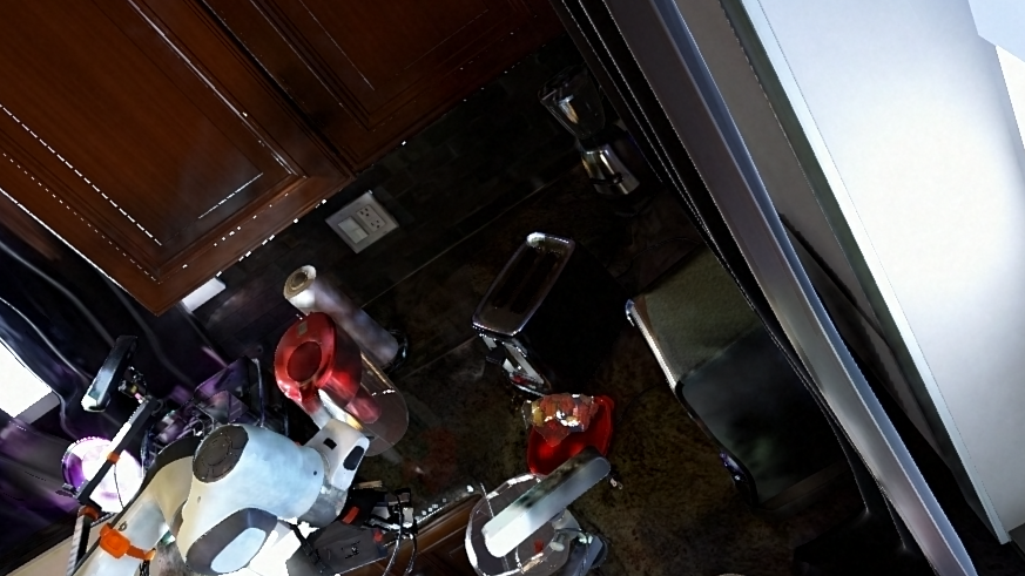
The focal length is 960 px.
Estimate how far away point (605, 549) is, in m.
1.20
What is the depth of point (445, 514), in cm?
178.3
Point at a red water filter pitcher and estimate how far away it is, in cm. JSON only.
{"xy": [369, 411], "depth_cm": 180.7}
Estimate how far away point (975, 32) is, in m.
0.70
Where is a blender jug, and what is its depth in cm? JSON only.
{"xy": [580, 93], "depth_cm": 181.0}
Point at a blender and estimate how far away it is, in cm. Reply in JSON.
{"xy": [618, 178], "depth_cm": 192.4}
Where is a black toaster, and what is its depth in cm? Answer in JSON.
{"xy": [570, 311], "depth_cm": 166.8}
